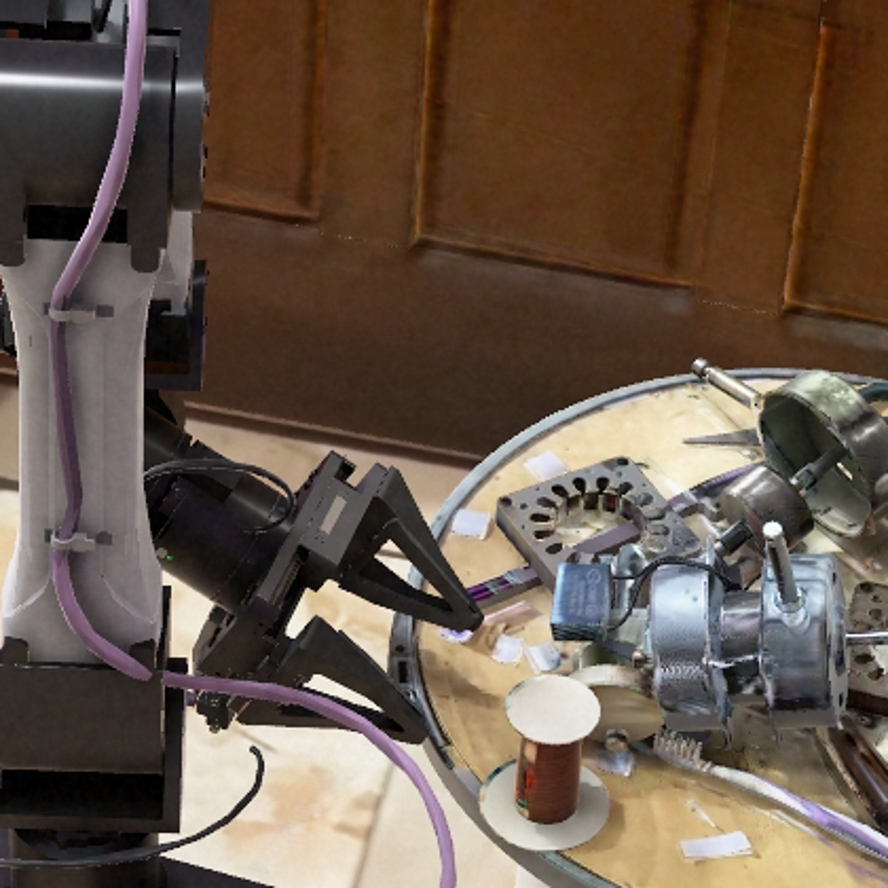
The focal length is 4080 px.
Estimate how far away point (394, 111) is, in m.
2.516
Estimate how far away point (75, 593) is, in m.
1.621
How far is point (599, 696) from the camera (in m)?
1.837
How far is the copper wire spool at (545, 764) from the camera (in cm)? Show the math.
Physical size ≈ 8.0 cm
Endpoints: (545, 674), (545, 852)
Size in the image = 852 - 674 = 178 px
Distance from the camera = focal length · physical size / size in the image = 4080 · 8.0 / 178 = 183.4 cm
